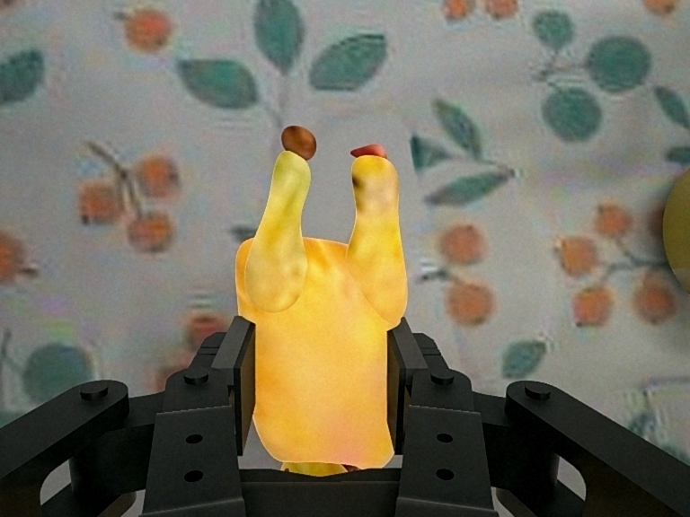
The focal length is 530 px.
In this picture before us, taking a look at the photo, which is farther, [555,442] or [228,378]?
[228,378]

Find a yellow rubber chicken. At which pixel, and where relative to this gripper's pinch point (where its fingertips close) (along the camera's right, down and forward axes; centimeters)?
(305,372), offset (-0.3, 0.2, -1.5)

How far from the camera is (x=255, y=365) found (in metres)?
0.14

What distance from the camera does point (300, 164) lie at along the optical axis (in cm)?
14.4

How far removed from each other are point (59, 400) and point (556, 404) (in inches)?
3.72

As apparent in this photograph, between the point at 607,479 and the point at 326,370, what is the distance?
6.9cm

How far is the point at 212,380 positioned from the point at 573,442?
0.07 metres

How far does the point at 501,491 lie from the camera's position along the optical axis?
11.0 centimetres

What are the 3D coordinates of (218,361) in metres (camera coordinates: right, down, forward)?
(-0.028, 0.023, 0.120)

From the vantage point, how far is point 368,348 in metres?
0.14

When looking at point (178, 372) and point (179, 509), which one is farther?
point (178, 372)

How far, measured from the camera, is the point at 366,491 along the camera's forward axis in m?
0.08

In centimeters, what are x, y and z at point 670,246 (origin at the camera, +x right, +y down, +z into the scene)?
(16.6, -0.6, 27.1)

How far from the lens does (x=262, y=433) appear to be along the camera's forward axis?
146mm

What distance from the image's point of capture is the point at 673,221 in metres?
0.27

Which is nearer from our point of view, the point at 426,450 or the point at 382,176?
the point at 426,450

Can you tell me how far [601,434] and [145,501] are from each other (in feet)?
0.24

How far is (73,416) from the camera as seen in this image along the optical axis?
95mm
